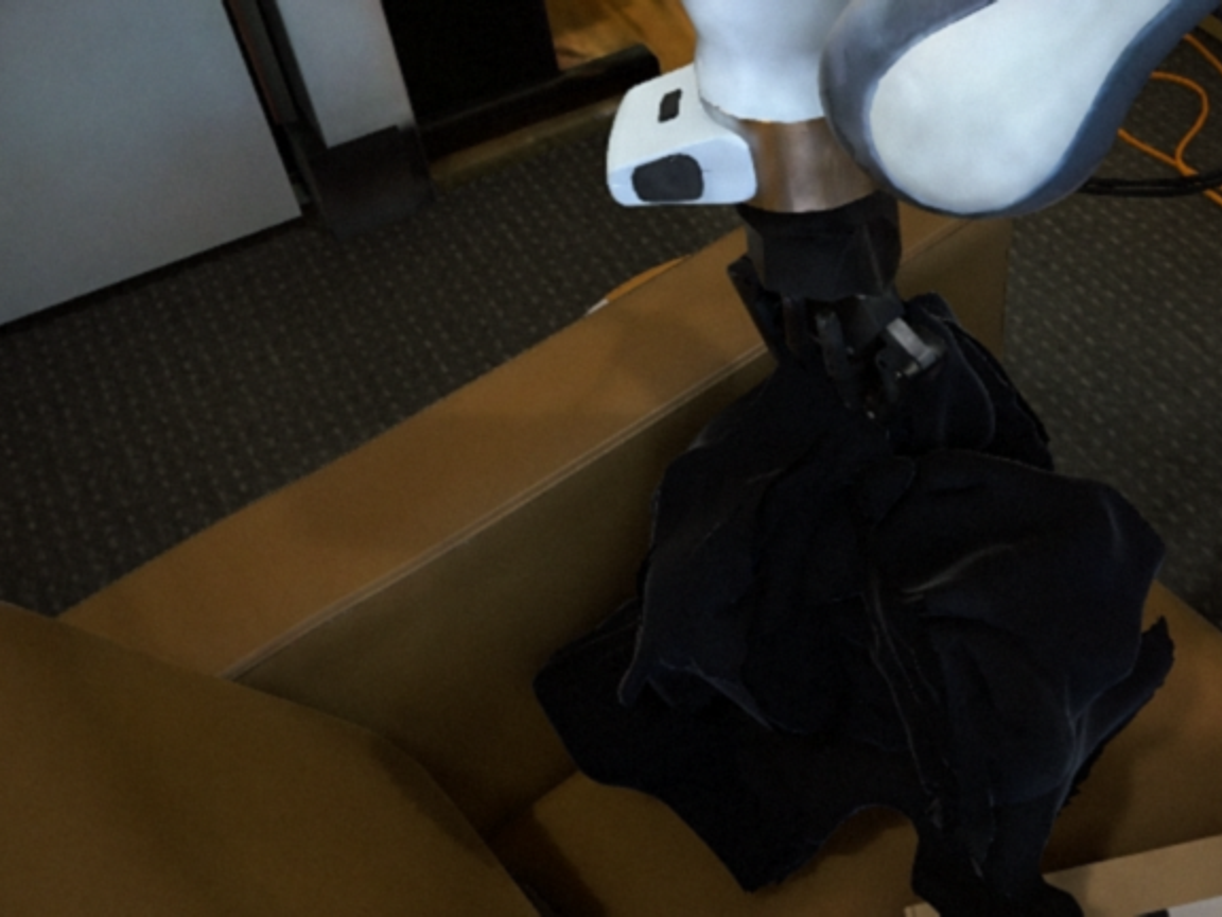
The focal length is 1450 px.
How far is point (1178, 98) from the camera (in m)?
2.194
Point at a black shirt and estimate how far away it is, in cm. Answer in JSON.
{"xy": [964, 714], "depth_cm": 65.2}
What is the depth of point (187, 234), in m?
1.976
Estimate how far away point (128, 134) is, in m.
1.847
